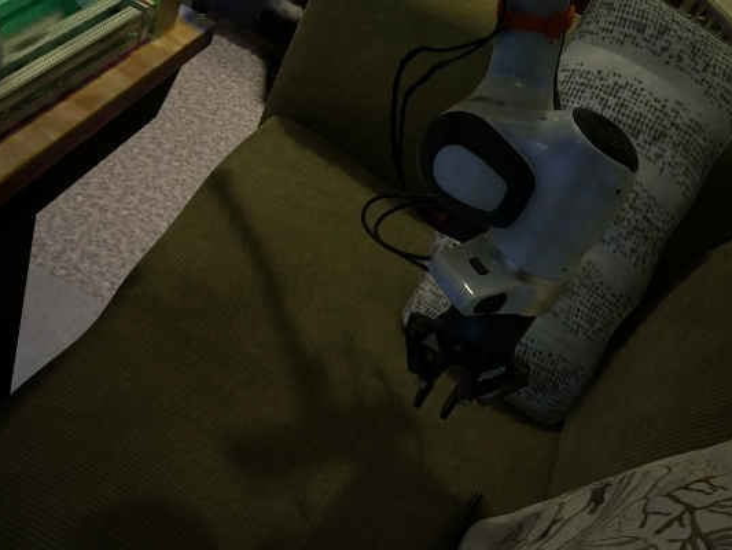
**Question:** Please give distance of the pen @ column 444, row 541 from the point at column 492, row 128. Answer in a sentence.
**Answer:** It comes to 0.464 m.

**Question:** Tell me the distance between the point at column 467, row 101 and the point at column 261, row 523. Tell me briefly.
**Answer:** About 0.467 m, straight-line.

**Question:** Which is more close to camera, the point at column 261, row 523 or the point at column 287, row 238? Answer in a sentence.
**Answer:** It looks like the point at column 261, row 523 is nearer.

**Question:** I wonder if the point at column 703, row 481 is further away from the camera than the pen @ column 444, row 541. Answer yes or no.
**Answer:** no

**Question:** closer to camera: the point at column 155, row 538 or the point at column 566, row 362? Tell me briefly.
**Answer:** the point at column 155, row 538

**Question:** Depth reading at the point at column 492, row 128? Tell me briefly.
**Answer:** Somewhere near 0.676 m.

